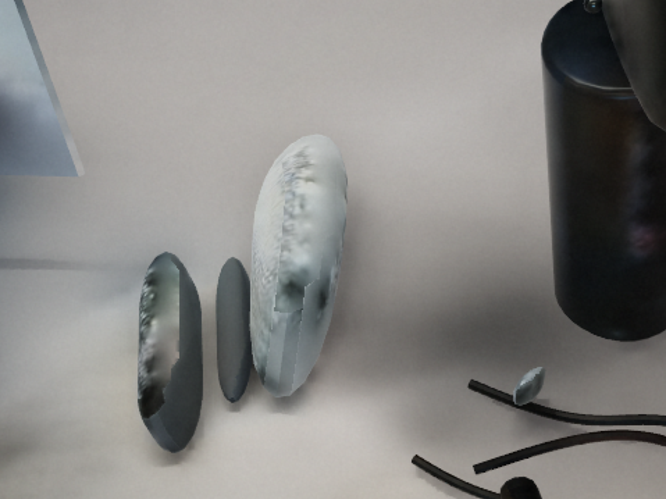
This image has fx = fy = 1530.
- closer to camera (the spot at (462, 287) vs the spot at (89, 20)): The spot at (462, 287)
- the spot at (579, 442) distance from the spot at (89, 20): 0.302 metres
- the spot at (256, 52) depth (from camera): 0.626 metres
